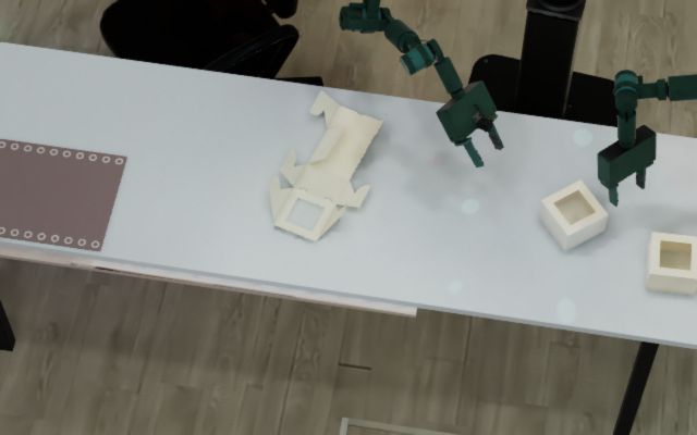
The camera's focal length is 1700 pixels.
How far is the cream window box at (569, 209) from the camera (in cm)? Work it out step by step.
Physical size ≈ 14.3 cm
Opposite edges: (559, 190), (586, 240)
Size in the image = √((586 − 559)² + (240 − 190)²) = 57 px
Depth = focal length × physical size / size in the image = 1700 × 14.3 / 57 = 426.5 cm
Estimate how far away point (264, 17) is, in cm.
515.5
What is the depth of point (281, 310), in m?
5.156
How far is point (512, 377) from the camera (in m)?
5.034
